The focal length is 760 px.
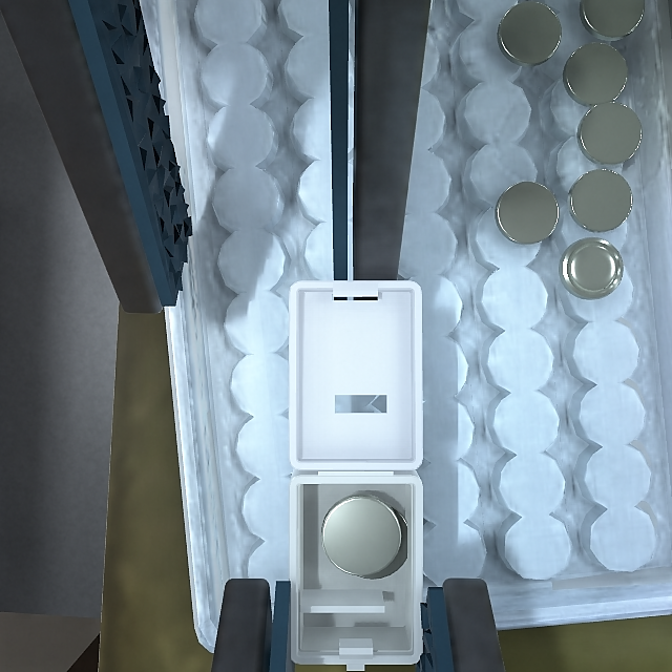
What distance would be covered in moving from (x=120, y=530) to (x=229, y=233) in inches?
2.62

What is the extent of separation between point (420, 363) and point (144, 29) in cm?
5.7

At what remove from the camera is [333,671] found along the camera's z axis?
157 millimetres

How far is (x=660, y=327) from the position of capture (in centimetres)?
14.2

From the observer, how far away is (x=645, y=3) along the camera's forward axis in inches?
5.45

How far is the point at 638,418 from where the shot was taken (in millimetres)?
141

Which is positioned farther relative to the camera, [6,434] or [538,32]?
[6,434]

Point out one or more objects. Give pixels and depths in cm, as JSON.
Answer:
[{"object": "white tray", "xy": [636, 580], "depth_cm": 14.1}, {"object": "button battery", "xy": [358, 538], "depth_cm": 10.8}]

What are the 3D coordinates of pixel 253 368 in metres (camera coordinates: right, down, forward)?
(-0.015, 0.006, 0.141)

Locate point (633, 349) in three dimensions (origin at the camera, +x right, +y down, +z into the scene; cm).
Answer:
(5.5, 0.2, 14.1)

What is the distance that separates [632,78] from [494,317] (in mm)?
53

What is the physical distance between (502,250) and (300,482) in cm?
6.2

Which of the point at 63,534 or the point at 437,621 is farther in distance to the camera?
the point at 63,534

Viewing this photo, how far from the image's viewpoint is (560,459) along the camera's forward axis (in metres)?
0.145

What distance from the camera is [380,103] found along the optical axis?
0.085 metres

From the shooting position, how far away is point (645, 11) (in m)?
0.139

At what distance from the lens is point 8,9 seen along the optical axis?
0.076 metres

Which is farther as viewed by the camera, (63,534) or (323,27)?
(63,534)
